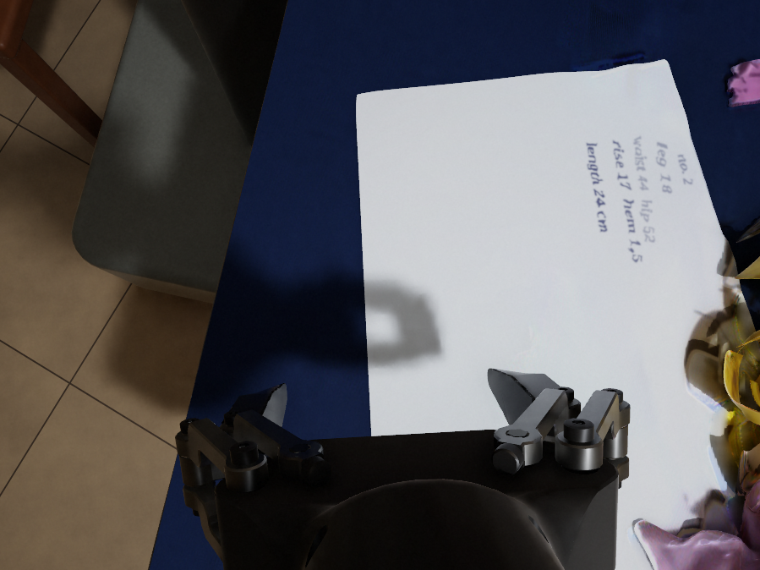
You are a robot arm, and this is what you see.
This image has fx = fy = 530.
What's the z-distance of the yellow measuring tape @ (734, 358) from the camera? (Unit: m) Tell me briefly. Depth: 0.254 m.
Sideways move to line up with the small pink scrap @ (757, 76), please. (Unit: m) Answer in a sentence. It's 0.201 m to the right.
Robot self-check: advance 0.18 m in gripper direction; still short of the small pink scrap @ (757, 76)? Yes or no? No
How far forward, along the gripper's axis, is the point at (364, 417) from the tips of the jaws? (Unit: m) Tell me briefly. About 0.029 m along the axis.
Should you shift left or right to be lined up with the yellow measuring tape @ (734, 358)? Tell me briefly. Right for the yellow measuring tape @ (734, 358).
What about the point at (325, 67), within 0.09 m of the jaw tips? Yes or no? No
